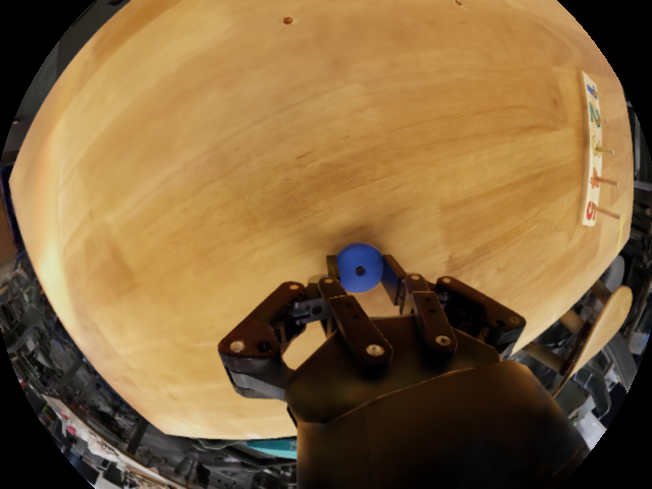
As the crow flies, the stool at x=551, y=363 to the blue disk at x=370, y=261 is 27.4 in.
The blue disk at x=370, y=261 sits 6.3 in from the camera.
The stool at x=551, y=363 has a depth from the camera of 14.1 in.
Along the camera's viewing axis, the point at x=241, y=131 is 5.5 in out.
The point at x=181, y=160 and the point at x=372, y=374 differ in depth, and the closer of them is the point at x=372, y=374.
